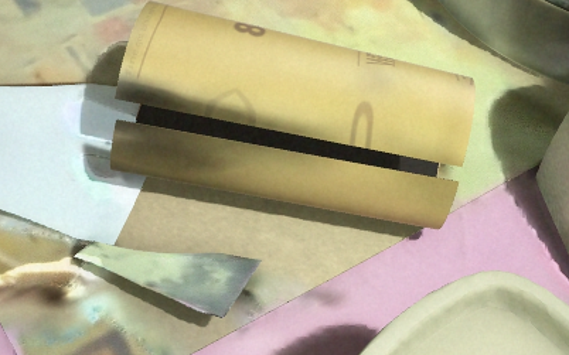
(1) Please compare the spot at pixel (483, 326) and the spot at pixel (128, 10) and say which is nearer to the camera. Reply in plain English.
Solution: The spot at pixel (483, 326) is closest.
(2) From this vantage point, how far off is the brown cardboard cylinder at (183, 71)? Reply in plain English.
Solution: I'd say 34.8 centimeters.
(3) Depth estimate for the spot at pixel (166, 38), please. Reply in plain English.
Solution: That's 35.2 centimeters.
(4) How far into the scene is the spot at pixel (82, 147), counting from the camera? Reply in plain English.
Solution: About 38.8 centimeters from the camera.
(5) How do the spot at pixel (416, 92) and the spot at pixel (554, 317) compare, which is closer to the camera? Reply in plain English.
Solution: The spot at pixel (554, 317), by the look of it.
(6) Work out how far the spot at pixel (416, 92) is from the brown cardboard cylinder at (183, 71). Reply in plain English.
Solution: Close to 9.0 centimeters.
